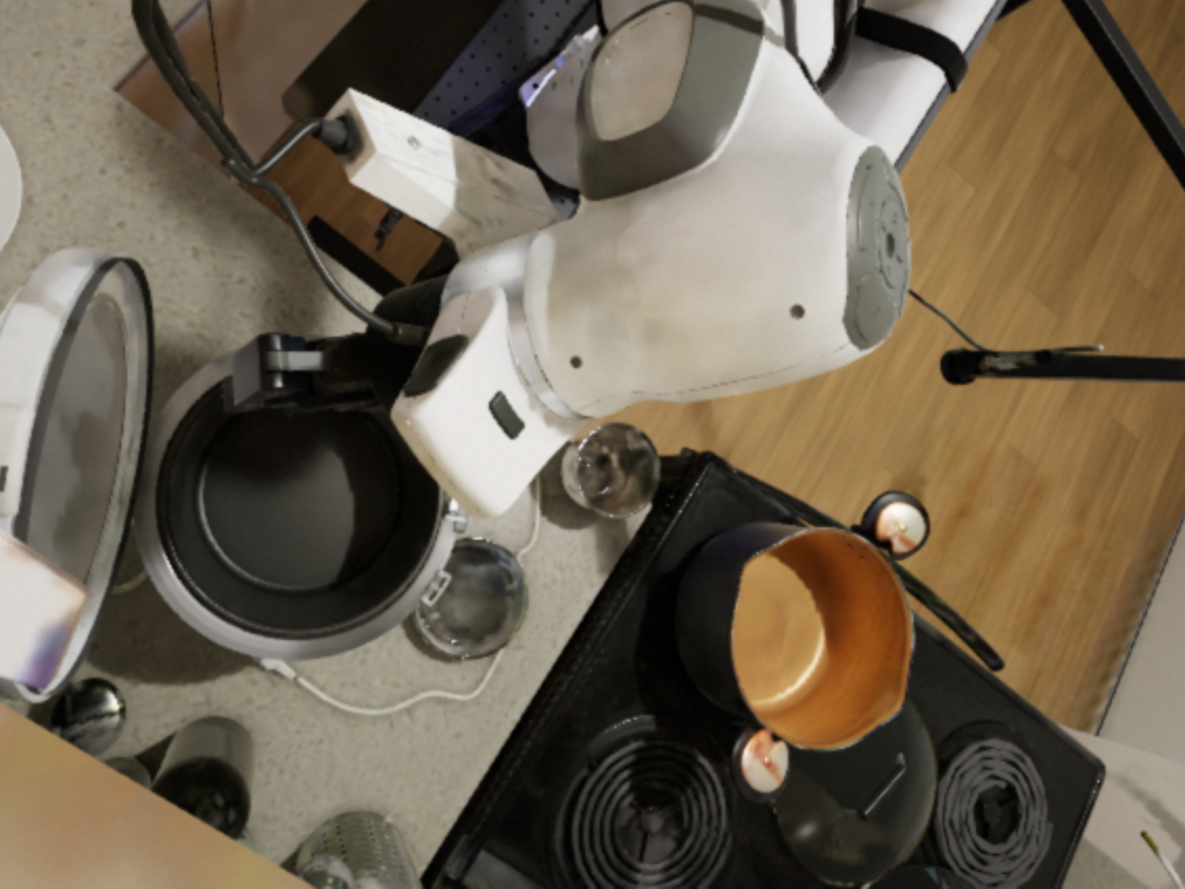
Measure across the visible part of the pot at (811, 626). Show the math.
True size ≈ 24.9 cm
Opposite edges: (690, 677), (913, 627)
Apparent size = √((913 - 690)² + (677 - 627)²) = 229 px
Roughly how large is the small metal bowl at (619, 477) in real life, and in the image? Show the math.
True size ≈ 11.1 cm
Opposite edges: (562, 470), (659, 470)
Apparent size = 659 - 562 = 97 px
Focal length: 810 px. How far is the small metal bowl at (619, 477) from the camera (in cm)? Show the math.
Distance = focal length × true size / apparent size = 810 × 11.1 / 97 = 92.7 cm
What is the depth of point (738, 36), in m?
0.313
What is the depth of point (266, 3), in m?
1.151
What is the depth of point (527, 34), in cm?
106.9
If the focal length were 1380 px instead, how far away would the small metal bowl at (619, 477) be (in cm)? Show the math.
Distance = focal length × true size / apparent size = 1380 × 11.1 / 97 = 157.9 cm
